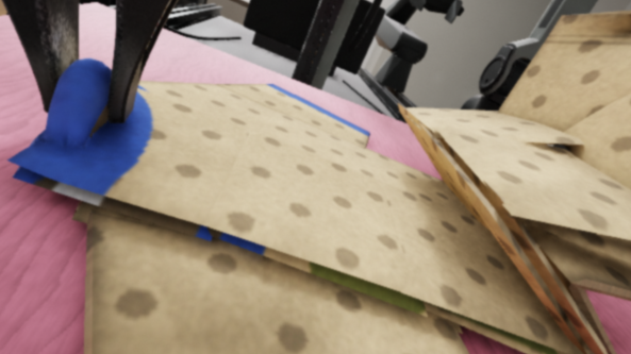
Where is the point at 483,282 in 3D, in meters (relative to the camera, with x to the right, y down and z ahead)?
(0.066, 0.041, 0.136)

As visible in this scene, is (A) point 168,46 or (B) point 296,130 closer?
(B) point 296,130

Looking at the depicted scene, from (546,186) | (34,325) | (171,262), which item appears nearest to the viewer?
(34,325)

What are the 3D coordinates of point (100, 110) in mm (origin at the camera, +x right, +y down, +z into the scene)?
(-68, -21, 112)

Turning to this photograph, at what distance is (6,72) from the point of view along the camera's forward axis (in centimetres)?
15.6

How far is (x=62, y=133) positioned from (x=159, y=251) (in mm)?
45

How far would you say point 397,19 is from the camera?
3.918ft

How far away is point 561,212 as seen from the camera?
0.102 meters

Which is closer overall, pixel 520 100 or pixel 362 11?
pixel 520 100

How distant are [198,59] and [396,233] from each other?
240 mm

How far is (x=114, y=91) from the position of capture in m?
0.117

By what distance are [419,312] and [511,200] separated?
4.6cm

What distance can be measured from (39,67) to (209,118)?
68mm

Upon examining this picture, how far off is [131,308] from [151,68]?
196mm

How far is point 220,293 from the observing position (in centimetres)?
9.2

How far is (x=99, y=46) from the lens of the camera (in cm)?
23.1

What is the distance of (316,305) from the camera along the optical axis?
0.102m

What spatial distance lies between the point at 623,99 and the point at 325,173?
0.482 feet

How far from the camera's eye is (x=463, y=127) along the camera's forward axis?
0.545 ft

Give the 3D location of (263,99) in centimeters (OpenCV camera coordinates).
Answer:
(-3.8, -5.7, 25.9)

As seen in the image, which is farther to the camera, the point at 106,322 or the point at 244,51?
the point at 244,51

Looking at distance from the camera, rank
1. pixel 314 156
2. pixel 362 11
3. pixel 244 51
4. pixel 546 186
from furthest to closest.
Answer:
pixel 244 51 → pixel 362 11 → pixel 314 156 → pixel 546 186

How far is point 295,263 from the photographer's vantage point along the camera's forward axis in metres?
0.110
